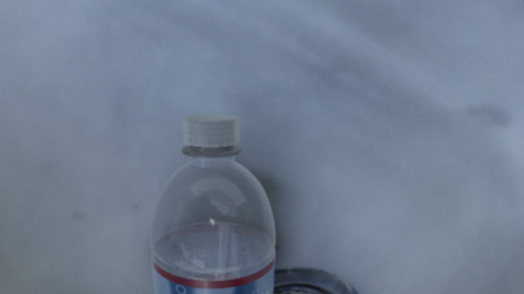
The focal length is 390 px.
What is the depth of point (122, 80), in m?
0.218
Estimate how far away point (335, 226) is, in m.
0.238
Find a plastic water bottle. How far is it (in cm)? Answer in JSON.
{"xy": [232, 234], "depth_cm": 17.0}
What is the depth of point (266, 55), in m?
0.210
